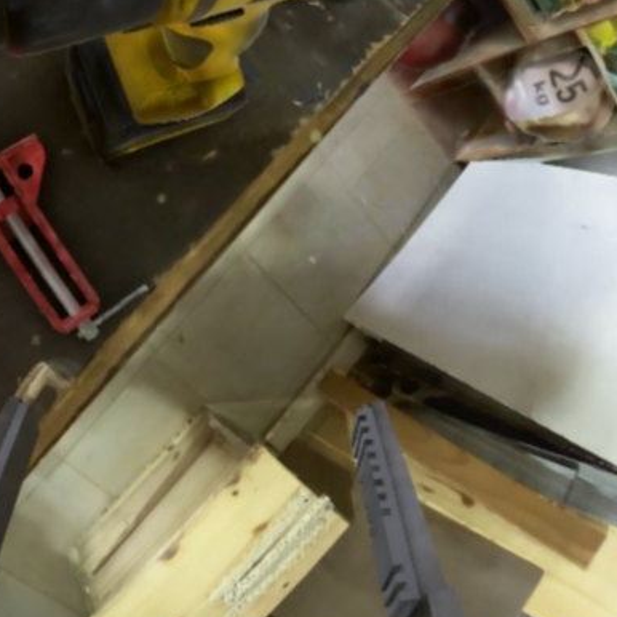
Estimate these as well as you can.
Q: Measure the spot at pixel [394, 144] to the spot at pixel [505, 560], straight line. (Unit: mm) Digits only.
A: 1138
Q: Measure the spot at pixel [63, 103] to the large white sheet @ [584, 280], straight line. (Unit: mm) Digits only.
A: 1116
Q: Measure the spot at pixel [254, 61] to the spot at pixel [175, 539], straight line. (Unit: mm) Digits only.
A: 859
Q: Measure the spot at pixel [35, 293] to the spot at pixel [229, 262], straight line. (Unit: mm) Digits only.
A: 1031
Q: please estimate depth for the large white sheet @ [584, 280]
(Unit: mm) Digits only.
A: 1071
Q: Would you say the spot at pixel [254, 61] or the spot at pixel [505, 560] is farther from the camera?
A: spot at pixel [505, 560]
Q: Does the camera see the spot at pixel [175, 539] from a shorter distance than the spot at pixel [63, 103]? (Y/N)
A: N
Q: depth from camera for the spot at pixel [35, 293]
(Unit: mm) Digits only.
A: 231
